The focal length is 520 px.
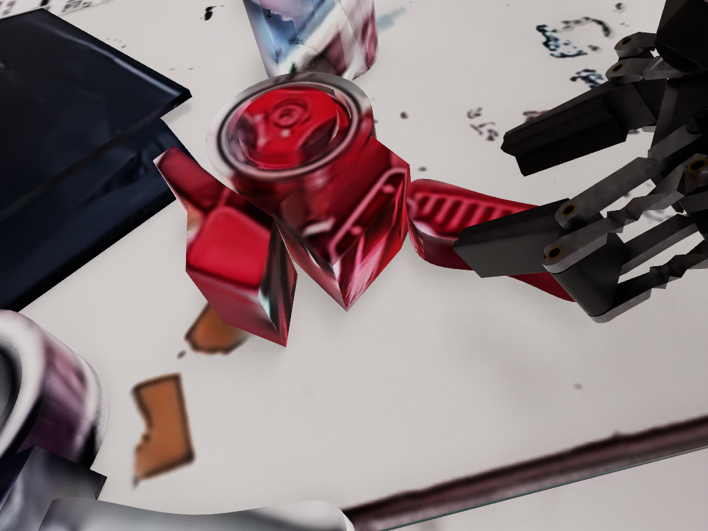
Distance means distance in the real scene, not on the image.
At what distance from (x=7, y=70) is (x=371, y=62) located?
328mm

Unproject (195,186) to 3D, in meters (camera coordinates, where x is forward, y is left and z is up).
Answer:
(0.289, 0.088, 0.044)

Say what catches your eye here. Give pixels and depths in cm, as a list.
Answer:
- red tape gun (343, 189): 28.0 cm

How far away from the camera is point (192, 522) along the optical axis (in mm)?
209

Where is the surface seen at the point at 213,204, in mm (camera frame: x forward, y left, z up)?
(279, 75, 33)

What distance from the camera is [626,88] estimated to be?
0.720ft

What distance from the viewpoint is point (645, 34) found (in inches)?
8.82

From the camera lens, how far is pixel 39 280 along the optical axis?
32.6 cm

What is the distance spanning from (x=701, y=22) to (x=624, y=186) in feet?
0.163

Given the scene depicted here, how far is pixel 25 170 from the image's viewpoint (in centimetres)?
38.0

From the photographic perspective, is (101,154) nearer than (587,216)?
No

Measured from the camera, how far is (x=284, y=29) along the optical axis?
1.197ft

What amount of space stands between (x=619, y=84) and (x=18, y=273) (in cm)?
35.4

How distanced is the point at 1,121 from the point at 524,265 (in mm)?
426

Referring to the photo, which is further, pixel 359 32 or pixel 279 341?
pixel 359 32

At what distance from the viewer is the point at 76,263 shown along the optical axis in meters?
0.335

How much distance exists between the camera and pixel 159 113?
40.1 cm

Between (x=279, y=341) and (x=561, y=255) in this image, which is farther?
(x=279, y=341)
